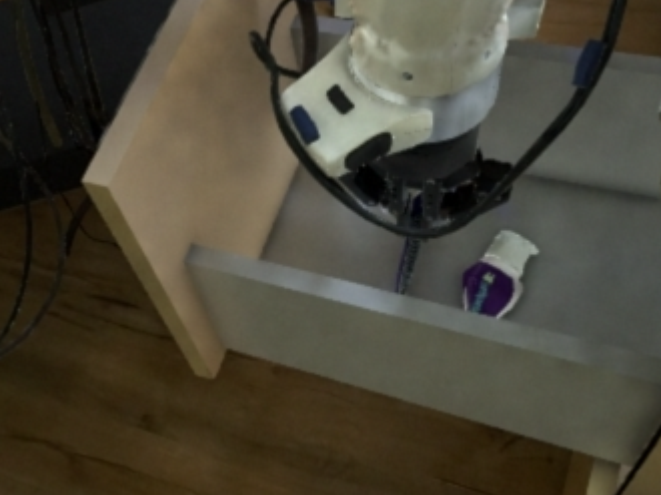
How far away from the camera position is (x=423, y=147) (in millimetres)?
570

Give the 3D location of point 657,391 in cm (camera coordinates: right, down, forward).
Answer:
(18.8, 8.6, 56.1)

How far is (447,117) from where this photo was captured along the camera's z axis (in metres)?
0.533

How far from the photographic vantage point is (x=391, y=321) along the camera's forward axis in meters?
0.597

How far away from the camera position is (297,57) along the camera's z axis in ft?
2.481

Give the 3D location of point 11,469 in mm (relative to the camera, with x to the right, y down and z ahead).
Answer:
(-428, 300, 1119)

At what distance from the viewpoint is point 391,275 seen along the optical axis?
76.6 centimetres

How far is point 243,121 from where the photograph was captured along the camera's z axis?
0.675 meters

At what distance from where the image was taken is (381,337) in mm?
625

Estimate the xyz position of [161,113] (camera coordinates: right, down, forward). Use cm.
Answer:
(-10.5, -8.4, 53.8)

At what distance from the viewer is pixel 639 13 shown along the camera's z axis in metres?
1.400

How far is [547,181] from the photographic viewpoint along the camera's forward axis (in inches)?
31.44
